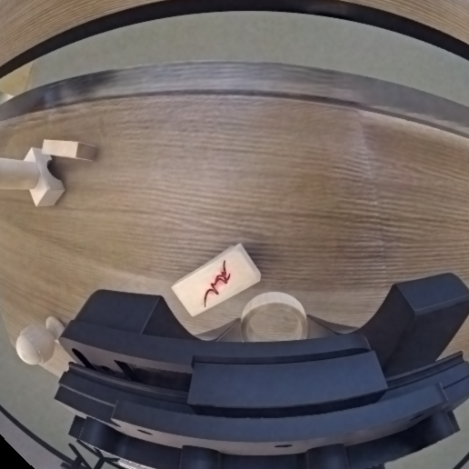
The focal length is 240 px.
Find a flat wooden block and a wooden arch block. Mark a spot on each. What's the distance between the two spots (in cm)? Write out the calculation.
Flat wooden block: at (214, 273), depth: about 16.0 cm
Wooden arch block: at (51, 194), depth: about 18.7 cm
Difference in the image plane: about 20.2 cm
Depth difference = 18.7 - 16.0 = 2.7 cm
Distance = sqrt(difference in the image plane^2 + depth difference^2) = sqrt(20.2^2 + 2.7^2) = 20.4 cm
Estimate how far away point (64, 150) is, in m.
0.173
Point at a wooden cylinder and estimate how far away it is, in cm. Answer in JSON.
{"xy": [14, 176], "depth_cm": 13.9}
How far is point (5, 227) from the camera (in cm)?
20.7
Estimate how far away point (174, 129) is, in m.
0.202
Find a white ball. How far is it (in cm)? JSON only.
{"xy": [26, 339], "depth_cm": 14.9}
